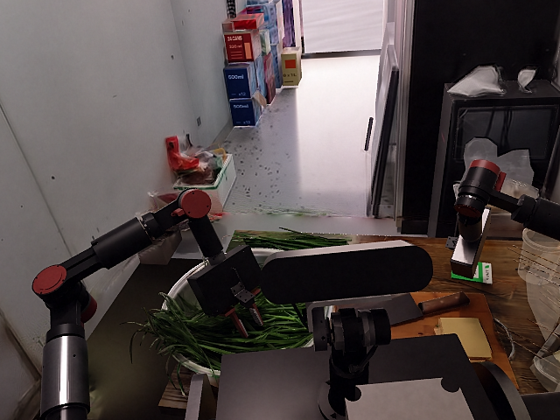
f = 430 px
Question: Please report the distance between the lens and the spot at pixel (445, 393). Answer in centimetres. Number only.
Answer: 20.3

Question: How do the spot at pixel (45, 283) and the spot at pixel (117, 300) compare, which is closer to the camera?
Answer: spot at pixel (45, 283)

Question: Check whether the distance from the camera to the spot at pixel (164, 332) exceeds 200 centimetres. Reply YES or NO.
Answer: NO

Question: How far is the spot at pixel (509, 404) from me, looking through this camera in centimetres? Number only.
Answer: 46.1

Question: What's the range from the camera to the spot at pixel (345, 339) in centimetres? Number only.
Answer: 38.7

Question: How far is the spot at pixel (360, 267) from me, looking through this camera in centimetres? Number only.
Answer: 38.3

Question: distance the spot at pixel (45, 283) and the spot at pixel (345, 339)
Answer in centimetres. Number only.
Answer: 57.7

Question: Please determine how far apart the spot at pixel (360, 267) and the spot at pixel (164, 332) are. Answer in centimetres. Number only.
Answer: 61.3

